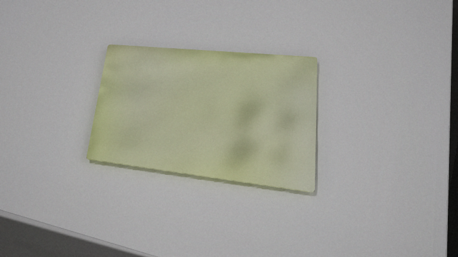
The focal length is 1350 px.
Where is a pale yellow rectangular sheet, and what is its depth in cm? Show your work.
Position in the image: (229, 138)
Endpoints: (98, 93), (315, 125)
Span in the image = √((315 − 98)² + (125 − 93)²) = 219 px
Physical span ≈ 7.3 cm
Depth = focal length × physical span / span in the image = 1350 × 7.3 / 219 = 45.0 cm
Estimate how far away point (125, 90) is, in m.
0.448
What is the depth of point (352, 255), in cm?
39.7
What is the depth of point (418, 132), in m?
0.439
